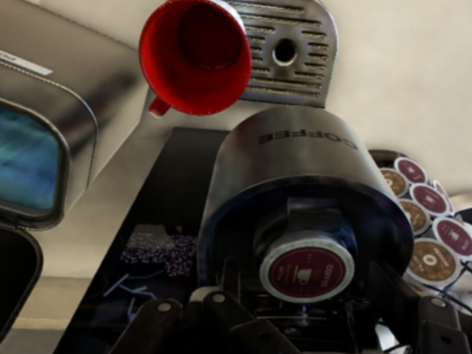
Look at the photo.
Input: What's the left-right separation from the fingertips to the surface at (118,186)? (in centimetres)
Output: Left 23.2 cm
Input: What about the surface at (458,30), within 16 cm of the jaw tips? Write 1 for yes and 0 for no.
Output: 0
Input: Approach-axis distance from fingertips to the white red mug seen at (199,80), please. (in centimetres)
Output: Around 19.1 cm
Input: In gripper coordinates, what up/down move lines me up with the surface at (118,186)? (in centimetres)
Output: Down 2.2 cm
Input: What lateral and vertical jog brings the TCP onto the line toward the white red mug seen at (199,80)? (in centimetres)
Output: Left 7.4 cm / up 12.2 cm
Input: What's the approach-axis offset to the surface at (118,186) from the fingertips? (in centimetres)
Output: Around 35.1 cm
